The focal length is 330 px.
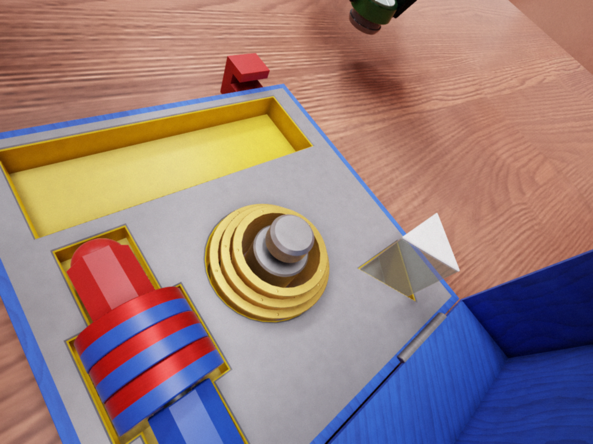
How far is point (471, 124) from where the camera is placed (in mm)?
357

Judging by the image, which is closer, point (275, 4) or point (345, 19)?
point (275, 4)

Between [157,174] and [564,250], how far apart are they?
346 millimetres

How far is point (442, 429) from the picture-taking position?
0.463 ft

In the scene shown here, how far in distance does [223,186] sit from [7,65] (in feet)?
0.493

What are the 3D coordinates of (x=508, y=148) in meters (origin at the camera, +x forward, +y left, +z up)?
(0.360, -0.235, 0.081)

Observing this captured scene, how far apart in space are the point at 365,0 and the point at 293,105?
138mm

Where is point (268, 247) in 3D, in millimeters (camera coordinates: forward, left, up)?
(131, 11, -10)

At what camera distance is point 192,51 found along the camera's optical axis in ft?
0.828

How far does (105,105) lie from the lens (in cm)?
19.9

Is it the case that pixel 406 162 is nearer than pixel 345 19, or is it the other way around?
pixel 406 162

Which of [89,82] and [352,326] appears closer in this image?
[352,326]

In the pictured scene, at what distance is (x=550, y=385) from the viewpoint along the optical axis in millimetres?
135

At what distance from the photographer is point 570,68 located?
0.612 meters

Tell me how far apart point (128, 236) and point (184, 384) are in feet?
0.237

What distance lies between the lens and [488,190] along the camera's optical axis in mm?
303

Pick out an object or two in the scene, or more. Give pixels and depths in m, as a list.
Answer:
- prism (428, 257): 0.149 m
- red-blue ring (142, 394): 0.097 m

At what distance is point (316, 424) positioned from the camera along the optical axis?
0.127 meters
